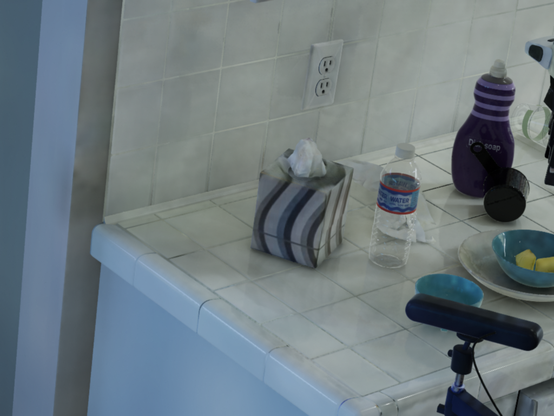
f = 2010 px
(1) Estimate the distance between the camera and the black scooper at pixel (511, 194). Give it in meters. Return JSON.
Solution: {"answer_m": 3.27}
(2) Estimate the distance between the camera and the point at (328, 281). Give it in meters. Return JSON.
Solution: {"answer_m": 3.04}
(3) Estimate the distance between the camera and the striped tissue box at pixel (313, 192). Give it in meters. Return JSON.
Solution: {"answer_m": 3.02}
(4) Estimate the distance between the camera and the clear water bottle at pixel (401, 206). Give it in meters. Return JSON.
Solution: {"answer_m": 3.05}
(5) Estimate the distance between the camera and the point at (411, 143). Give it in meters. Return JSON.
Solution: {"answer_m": 3.53}
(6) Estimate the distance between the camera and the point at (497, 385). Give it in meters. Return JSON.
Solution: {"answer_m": 2.87}
